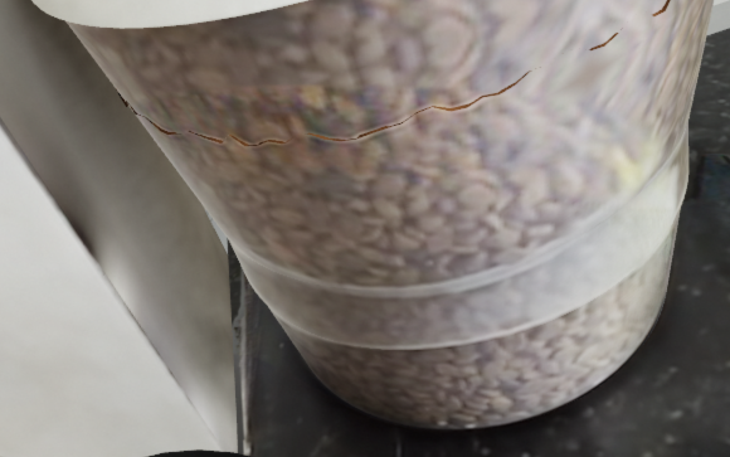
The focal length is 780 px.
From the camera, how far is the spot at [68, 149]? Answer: approximately 23.5 centimetres
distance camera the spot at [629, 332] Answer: approximately 28.4 centimetres
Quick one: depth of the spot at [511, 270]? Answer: approximately 23.3 centimetres
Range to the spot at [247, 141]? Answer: approximately 19.7 centimetres
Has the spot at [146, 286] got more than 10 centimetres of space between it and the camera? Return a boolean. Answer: true
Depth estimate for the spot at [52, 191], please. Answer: approximately 21.2 centimetres
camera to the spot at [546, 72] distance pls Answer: approximately 18.5 centimetres
